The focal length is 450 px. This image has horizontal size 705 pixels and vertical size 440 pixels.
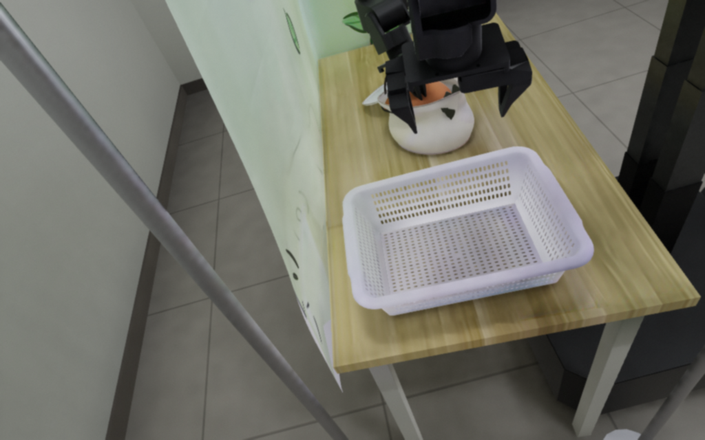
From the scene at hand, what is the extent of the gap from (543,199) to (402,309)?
29.2cm

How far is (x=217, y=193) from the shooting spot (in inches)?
90.59

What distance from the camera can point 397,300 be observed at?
0.65m

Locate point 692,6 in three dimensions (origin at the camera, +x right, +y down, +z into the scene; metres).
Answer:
(0.578, -0.363, 0.766)

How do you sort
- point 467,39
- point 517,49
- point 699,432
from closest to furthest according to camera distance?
1. point 467,39
2. point 517,49
3. point 699,432

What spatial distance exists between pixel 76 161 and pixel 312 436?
1.33 m

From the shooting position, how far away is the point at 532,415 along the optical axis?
4.188ft

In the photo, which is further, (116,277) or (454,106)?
(116,277)

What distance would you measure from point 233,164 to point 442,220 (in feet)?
5.90

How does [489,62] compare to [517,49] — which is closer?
[489,62]

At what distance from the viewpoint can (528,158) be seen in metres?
0.78

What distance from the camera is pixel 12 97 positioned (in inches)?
58.58

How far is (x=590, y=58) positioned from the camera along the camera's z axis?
90.74 inches

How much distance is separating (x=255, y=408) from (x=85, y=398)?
530 mm

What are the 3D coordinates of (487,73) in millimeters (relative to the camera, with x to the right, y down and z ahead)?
(134, -145, 449)

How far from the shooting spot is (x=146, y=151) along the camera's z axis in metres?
2.30

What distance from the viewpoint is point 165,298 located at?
191.0 cm
